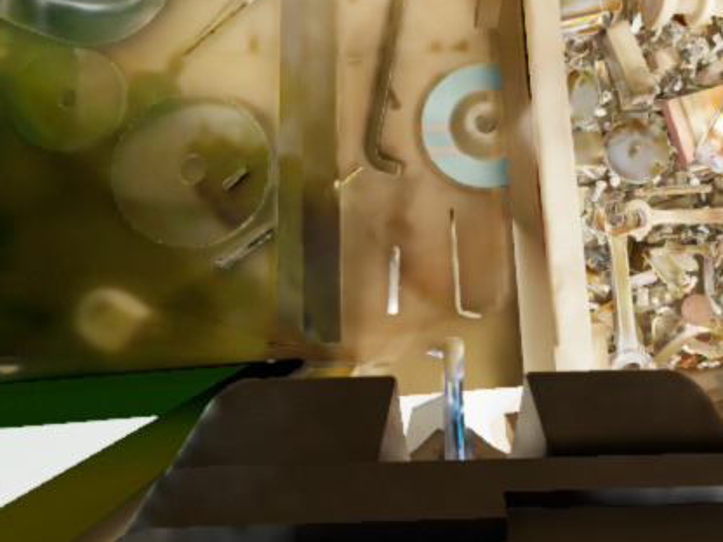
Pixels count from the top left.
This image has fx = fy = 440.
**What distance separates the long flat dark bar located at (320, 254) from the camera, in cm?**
34.4

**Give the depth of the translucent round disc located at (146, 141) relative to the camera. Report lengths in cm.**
36.6

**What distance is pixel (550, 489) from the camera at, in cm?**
3.7

